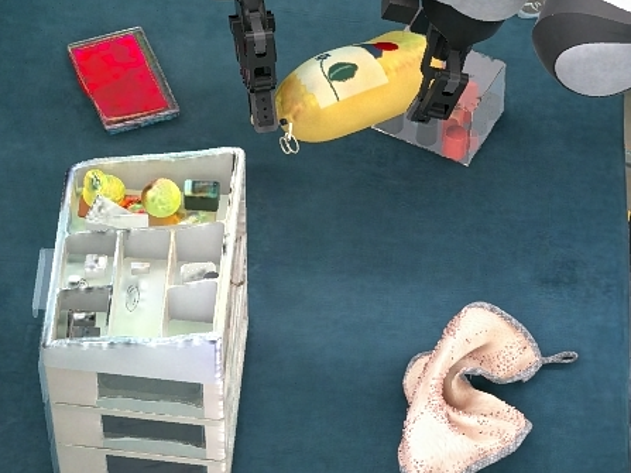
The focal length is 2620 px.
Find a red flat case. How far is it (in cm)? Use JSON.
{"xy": [120, 93], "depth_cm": 264.7}
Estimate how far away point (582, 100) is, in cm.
270.9
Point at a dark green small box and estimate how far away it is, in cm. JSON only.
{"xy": [205, 194], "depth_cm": 230.3}
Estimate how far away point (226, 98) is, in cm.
267.1
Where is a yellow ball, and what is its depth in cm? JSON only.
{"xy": [161, 205], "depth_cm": 228.6}
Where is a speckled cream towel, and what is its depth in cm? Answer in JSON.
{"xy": [438, 407], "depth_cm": 236.2}
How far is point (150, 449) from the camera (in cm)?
229.2
